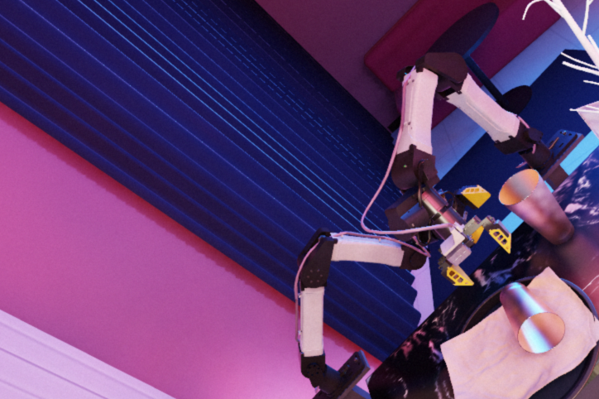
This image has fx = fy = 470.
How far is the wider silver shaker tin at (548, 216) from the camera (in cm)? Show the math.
Physical size ≈ 18.0 cm
Opposite edges: (510, 178), (570, 238)
Size in the image = sqrt((570 - 510)^2 + (238 - 178)^2) = 85 px
Distance from the camera = focal length * physical size / size in the image = 470 * 18.0 / 85 = 99.5 cm
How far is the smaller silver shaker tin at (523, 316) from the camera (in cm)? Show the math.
Physical size ≈ 14.2 cm
Opposite edges: (499, 295), (556, 345)
Size in the image = sqrt((556 - 499)^2 + (345 - 295)^2) = 76 px
Distance from the camera = focal length * physical size / size in the image = 470 * 14.2 / 76 = 87.8 cm
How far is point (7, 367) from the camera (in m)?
1.12
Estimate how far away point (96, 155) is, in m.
1.74
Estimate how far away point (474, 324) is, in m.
1.05
